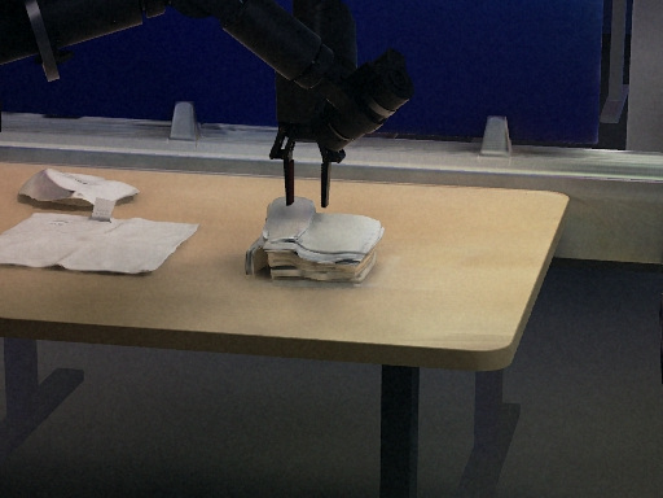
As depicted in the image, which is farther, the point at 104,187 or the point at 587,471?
the point at 587,471

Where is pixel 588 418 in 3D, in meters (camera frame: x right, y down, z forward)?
(0.594, 0.391, 4.490)

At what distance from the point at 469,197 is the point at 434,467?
915mm

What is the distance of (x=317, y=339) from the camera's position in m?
2.716

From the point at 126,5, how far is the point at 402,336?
0.614m

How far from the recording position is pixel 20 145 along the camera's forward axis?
3.707 meters

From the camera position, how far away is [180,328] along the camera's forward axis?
275.7 cm

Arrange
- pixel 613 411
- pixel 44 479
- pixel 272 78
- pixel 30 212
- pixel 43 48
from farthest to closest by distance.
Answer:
1. pixel 613 411
2. pixel 44 479
3. pixel 272 78
4. pixel 30 212
5. pixel 43 48

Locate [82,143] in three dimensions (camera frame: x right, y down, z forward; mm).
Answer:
(-473, -200, 3684)

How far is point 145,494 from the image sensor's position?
13.287 feet

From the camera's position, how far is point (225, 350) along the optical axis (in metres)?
2.747

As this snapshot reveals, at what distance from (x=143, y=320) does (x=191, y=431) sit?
5.377ft

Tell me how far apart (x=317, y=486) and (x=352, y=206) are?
893mm

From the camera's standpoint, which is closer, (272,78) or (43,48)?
(43,48)

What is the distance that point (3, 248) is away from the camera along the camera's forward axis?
10.264 feet

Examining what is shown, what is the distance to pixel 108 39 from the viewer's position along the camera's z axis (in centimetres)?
364.4

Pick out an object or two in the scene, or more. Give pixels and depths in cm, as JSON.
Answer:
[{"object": "flat white towel", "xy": [128, 247], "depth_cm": 314.0}, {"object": "crumpled white cloth", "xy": [45, 186], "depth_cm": 340.4}]

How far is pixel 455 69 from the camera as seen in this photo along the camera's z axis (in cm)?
352.0
